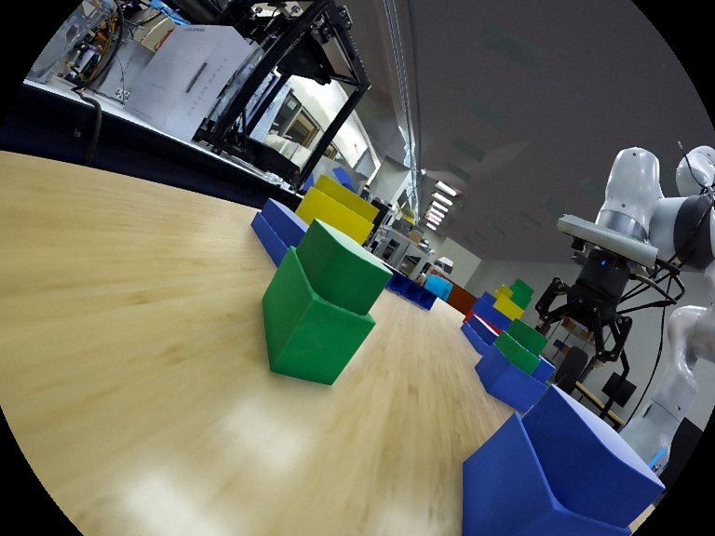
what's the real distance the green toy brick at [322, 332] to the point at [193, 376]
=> Taking depth into account, the green toy brick at [322, 332] and the point at [193, 376] are 2.0 inches apart.
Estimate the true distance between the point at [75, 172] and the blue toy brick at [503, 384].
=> In the real scene, the point at [75, 172] and the blue toy brick at [503, 384] are separated by 16.6 inches, point to point.
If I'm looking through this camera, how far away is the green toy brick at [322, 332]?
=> The image puts the green toy brick at [322, 332] at a depth of 3.9 inches.
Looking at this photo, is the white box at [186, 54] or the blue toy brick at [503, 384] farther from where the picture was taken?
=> Of the white box at [186, 54] and the blue toy brick at [503, 384], the one with the larger depth is the white box.
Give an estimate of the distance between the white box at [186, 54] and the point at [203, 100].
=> A straight line from the white box at [186, 54] to the point at [203, 100] would be 4.2 inches long.
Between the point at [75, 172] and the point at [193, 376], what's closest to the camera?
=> Of the point at [75, 172] and the point at [193, 376], the one in front from the camera's view is the point at [193, 376].
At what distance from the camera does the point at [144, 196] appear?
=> The point at [144, 196] appears at a camera distance of 6.6 inches.
